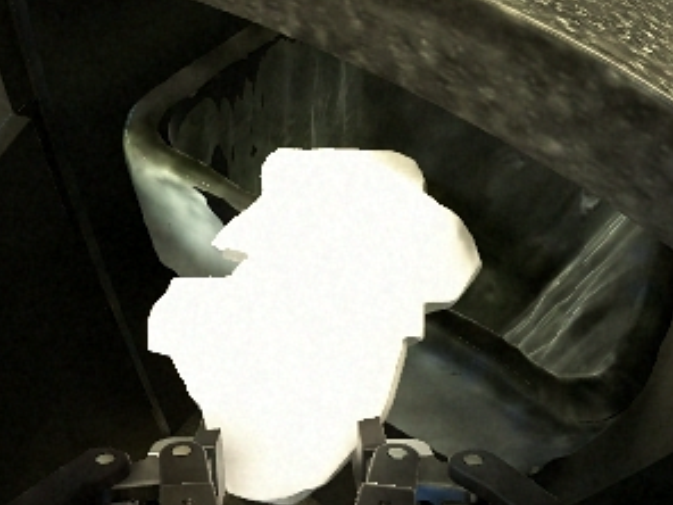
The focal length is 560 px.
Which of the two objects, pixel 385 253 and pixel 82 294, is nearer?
pixel 385 253

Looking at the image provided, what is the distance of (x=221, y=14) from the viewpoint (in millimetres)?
453

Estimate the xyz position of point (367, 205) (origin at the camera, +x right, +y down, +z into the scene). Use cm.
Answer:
(0.9, -1.4, 16.3)

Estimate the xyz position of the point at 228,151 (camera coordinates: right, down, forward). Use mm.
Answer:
(-94, -90, 481)

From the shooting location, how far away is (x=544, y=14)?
11.3 cm

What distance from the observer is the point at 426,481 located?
12.7 centimetres

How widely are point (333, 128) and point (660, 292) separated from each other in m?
0.417

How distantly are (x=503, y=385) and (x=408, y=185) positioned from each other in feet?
0.518

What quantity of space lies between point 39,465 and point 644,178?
513 mm

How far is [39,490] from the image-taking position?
0.104 metres

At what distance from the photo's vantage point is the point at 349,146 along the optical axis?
0.690 meters

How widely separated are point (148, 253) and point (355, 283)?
44.1 centimetres

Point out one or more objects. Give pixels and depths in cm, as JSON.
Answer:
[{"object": "white crumpled paper", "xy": [353, 221], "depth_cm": 16.2}]

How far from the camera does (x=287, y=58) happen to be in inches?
19.36

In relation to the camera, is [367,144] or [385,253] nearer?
[385,253]

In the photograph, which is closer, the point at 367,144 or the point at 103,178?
the point at 103,178

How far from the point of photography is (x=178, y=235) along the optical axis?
38.9 cm

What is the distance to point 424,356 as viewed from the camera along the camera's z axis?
0.304 m
